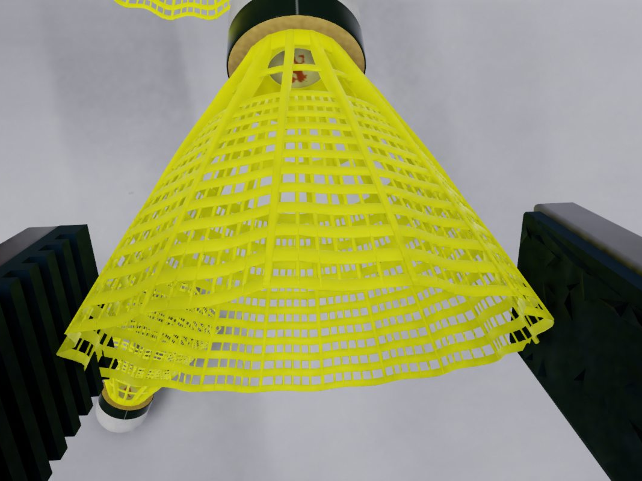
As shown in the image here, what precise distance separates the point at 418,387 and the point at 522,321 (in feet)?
0.715

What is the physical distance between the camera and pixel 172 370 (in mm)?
86

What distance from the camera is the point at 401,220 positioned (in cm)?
9.1

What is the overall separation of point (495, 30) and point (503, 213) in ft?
0.319

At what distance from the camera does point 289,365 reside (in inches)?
10.69

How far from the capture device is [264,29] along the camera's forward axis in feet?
0.273

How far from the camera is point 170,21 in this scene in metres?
0.253

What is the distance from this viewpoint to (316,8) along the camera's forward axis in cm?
8.2

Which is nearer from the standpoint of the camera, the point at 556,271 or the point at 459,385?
the point at 556,271

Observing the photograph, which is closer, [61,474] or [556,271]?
[556,271]

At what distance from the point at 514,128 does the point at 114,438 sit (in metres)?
0.281

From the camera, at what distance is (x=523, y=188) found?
264mm

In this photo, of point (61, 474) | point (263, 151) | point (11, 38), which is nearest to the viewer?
point (263, 151)

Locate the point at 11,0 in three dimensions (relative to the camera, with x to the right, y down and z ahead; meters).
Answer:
(-0.161, -0.125, 0.250)

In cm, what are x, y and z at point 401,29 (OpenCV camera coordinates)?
(4.2, -11.2, 25.5)

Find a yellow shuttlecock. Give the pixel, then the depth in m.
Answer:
[323,62], 0.074 m

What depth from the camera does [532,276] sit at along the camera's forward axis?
68mm

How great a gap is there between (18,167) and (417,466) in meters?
0.277
